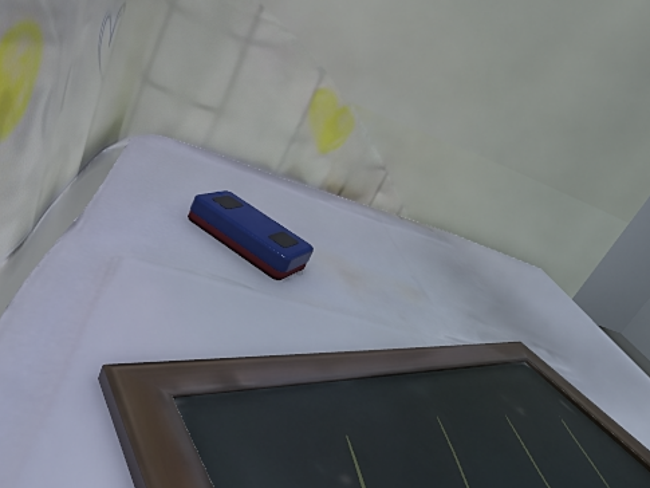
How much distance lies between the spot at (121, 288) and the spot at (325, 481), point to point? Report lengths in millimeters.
172
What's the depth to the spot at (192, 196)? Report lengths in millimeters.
496
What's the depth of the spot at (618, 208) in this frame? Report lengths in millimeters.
820
